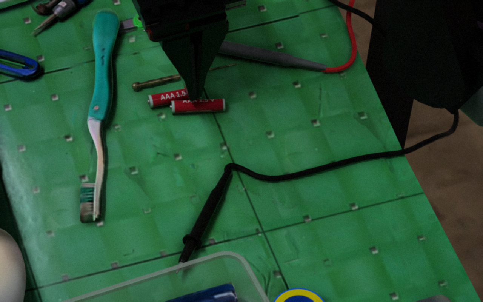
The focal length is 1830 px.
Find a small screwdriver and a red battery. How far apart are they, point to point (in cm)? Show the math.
Small screwdriver: pixel (172, 77), depth ≈ 146.6 cm
Red battery: pixel (200, 106), depth ≈ 144.4 cm
Difference in the image plane ≈ 3.3 cm
Depth difference = 146.6 - 144.4 = 2.2 cm
Distance = sqrt(difference in the image plane^2 + depth difference^2) = sqrt(3.3^2 + 2.2^2) = 4.0 cm
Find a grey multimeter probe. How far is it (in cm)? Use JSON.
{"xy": [265, 53], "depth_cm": 147.8}
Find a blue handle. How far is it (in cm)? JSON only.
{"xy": [31, 72], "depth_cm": 145.8}
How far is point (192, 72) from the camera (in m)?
1.407
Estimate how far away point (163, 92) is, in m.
1.452
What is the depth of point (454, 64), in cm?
118.7
